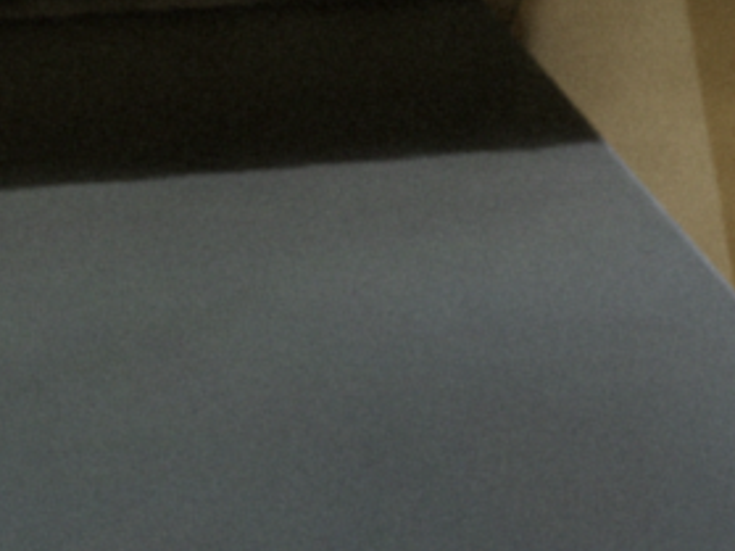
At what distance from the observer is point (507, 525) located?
76 millimetres

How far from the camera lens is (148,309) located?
4.26 inches

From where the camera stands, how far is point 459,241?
11.8 centimetres

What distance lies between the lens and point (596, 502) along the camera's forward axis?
7.8 centimetres

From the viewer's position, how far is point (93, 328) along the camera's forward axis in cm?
10.5

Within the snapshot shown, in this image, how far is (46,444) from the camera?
0.088 metres

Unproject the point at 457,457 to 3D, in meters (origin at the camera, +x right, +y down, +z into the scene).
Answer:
(0.006, 0.013, 0.084)

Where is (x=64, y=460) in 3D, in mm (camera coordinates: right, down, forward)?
(-21, 13, 86)

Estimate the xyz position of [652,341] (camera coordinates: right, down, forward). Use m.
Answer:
(0.023, 0.005, 0.097)

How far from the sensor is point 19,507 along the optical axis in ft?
0.266

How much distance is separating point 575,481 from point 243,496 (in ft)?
0.072

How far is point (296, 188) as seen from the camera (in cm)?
13.5

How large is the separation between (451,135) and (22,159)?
0.053 meters

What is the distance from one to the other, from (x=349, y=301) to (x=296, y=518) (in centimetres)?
3.2

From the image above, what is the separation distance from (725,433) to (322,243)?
0.160 feet

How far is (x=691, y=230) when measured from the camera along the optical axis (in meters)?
0.210
